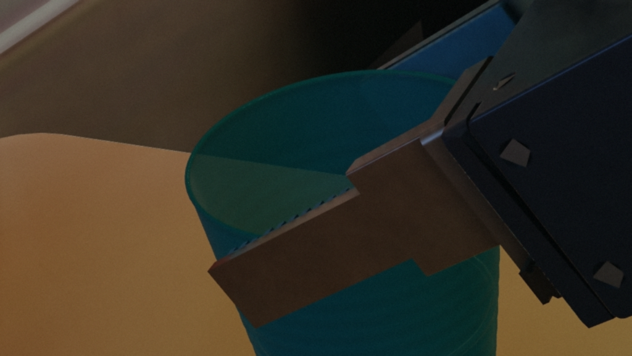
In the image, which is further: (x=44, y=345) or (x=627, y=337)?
(x=44, y=345)

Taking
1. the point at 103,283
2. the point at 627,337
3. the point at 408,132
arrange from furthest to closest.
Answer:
the point at 103,283 > the point at 627,337 > the point at 408,132

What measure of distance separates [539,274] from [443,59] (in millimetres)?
135

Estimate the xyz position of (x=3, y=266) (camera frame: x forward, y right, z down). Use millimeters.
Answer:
(753, -141, 40)

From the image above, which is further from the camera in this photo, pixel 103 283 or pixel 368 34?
pixel 368 34

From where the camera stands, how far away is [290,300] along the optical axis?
0.35 metres

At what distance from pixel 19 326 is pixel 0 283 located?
0.132 feet

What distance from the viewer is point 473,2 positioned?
1176 millimetres

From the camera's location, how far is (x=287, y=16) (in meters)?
1.16

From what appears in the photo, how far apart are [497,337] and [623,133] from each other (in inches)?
15.58

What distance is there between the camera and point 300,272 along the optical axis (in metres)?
0.35

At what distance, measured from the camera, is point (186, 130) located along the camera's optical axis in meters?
1.08

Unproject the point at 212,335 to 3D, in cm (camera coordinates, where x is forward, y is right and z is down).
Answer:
(67.6, -4.2, 6.4)

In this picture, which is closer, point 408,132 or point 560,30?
point 560,30

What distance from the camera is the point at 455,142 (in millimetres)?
268

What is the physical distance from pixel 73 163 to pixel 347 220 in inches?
20.20

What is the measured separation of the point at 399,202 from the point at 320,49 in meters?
0.88

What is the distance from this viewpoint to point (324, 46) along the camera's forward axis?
1205mm

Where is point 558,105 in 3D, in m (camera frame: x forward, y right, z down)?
(0.256, 0.037, -0.011)

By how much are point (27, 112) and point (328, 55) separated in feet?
1.06

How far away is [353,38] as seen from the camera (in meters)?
1.24

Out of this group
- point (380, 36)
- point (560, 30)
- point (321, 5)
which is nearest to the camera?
point (560, 30)

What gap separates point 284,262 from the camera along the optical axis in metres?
0.35
